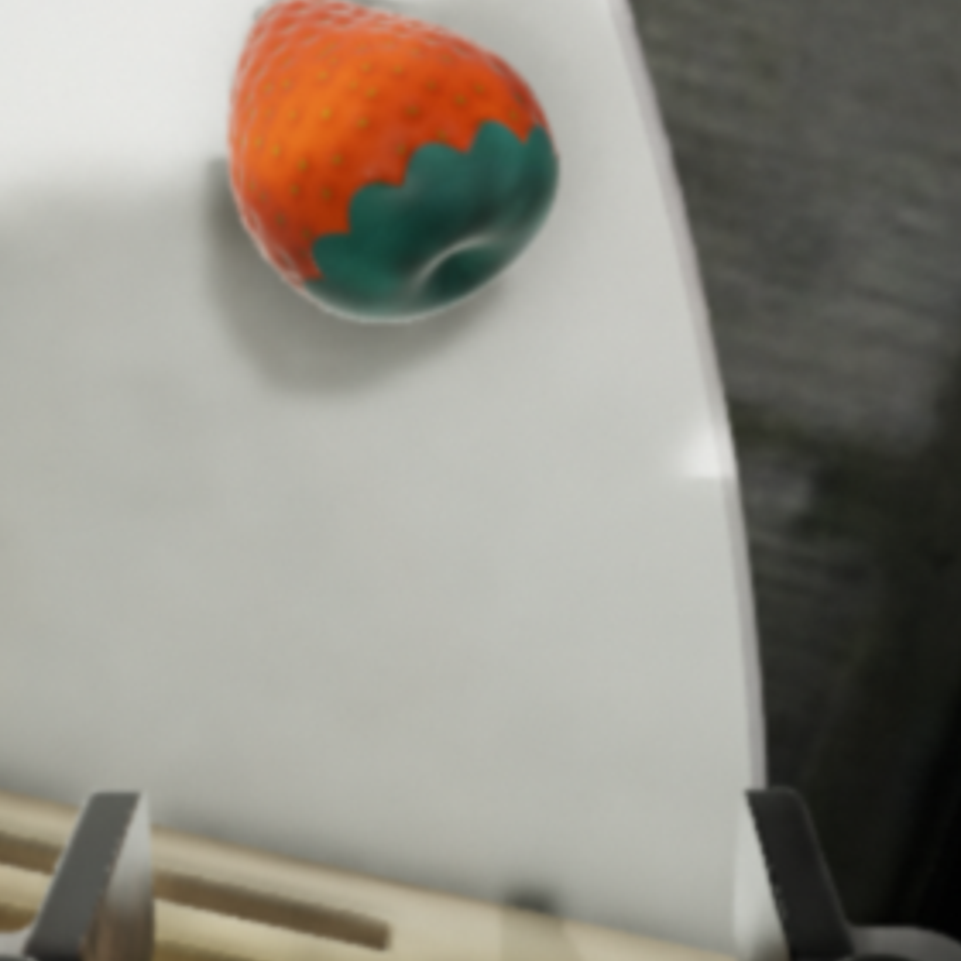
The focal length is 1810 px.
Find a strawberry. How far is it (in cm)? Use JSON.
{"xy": [461, 169], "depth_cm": 23.1}
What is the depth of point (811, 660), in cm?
108.2
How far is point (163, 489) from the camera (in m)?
0.284
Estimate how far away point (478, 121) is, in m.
0.233
